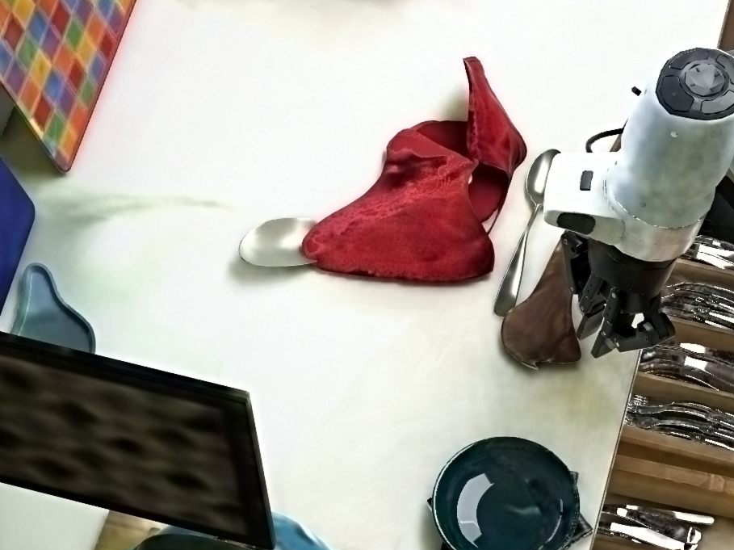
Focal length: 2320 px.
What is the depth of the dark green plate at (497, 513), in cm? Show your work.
Physical size ≈ 12.9 cm
Opposite edges: (431, 504), (579, 504)
Size in pixels = 579 - 431 = 148 px
Depth = focal length * physical size / size in pixels = 2320 * 12.9 / 148 = 202.2 cm
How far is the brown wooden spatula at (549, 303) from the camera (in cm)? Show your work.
Physical size ≈ 5.8 cm
Opposite edges: (510, 309), (572, 300)
Size in pixels = sqrt((572 - 510)^2 + (309 - 300)^2) = 63 px
Depth = focal length * physical size / size in pixels = 2320 * 5.8 / 63 = 213.6 cm
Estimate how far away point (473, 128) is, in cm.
215.5
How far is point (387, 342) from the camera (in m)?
2.12
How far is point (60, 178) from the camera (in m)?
2.20
